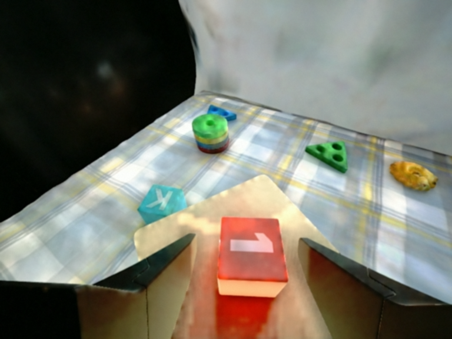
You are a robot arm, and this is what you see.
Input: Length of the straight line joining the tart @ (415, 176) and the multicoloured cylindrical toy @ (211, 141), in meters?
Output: Around 0.228 meters.
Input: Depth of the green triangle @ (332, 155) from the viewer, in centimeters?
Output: Looks like 23.5 centimeters.
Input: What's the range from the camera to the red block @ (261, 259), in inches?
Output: Depth: 3.3 inches.
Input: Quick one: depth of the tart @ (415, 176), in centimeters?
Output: The tart @ (415, 176) sits about 20.9 centimeters away.
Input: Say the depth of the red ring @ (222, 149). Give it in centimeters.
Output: Close to 24.9 centimeters.
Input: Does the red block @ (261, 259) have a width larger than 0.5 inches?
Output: Yes.
